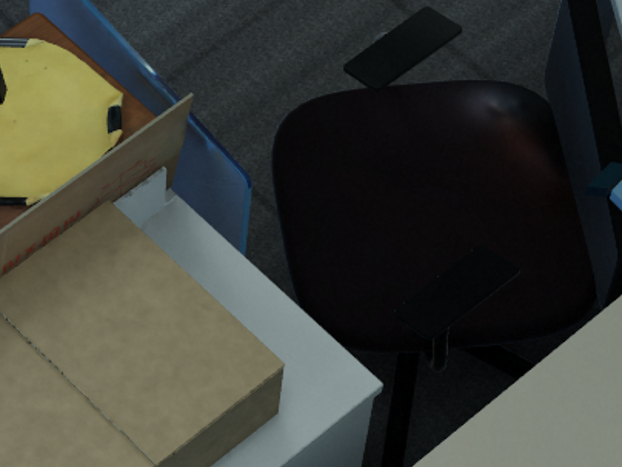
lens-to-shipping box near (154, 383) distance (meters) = 4.00
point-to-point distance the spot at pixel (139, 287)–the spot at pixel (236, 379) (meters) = 0.21
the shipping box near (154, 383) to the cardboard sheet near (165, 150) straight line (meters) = 0.39
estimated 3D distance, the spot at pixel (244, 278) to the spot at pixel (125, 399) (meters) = 0.37
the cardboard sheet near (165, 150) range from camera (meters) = 4.21
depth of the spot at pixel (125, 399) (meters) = 3.98
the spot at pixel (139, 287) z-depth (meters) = 4.09
